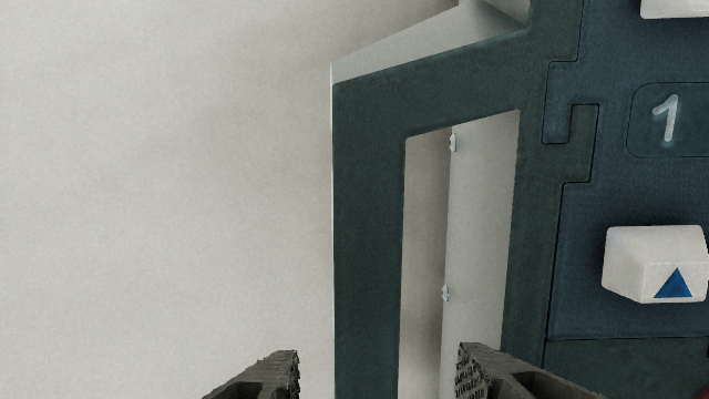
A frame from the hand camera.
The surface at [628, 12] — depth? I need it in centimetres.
approx. 14.1 centimetres
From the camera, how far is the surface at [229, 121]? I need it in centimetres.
approx. 22.8 centimetres
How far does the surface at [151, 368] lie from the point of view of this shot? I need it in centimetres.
approx. 25.9 centimetres
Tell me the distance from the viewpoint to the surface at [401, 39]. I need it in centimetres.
approx. 16.3 centimetres
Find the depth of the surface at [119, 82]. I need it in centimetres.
approx. 22.2 centimetres
